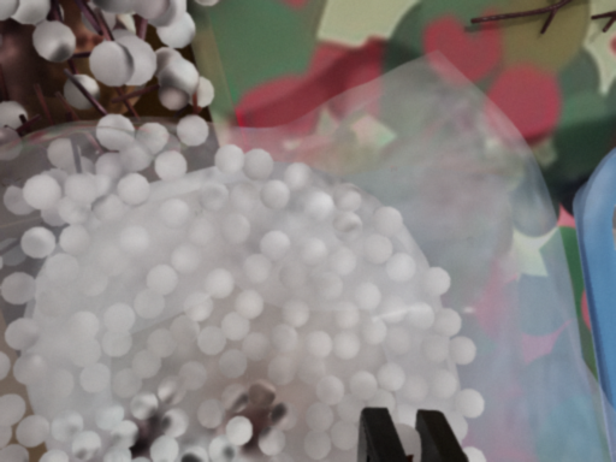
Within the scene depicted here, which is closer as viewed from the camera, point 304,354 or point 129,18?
point 304,354

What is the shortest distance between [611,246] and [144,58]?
0.18 meters

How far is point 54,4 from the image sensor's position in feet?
0.67

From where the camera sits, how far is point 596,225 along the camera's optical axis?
0.22 meters

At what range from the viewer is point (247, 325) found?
0.826 ft

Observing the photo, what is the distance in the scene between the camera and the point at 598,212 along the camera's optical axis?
220 mm

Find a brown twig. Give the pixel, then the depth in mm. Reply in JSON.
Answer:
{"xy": [555, 9], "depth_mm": 269}

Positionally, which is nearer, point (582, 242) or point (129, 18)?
point (582, 242)

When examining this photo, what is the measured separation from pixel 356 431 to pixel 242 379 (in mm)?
57

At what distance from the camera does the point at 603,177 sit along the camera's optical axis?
219 mm

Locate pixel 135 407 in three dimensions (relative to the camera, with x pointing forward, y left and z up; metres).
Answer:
(0.255, 0.076, -0.078)

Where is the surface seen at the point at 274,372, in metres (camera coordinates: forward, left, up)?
(0.255, 0.015, -0.062)

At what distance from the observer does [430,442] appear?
0.473 feet

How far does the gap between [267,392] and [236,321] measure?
0.04 metres

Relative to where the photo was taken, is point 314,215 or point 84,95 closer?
point 84,95

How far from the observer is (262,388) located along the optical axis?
25.6cm

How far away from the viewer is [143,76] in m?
0.17
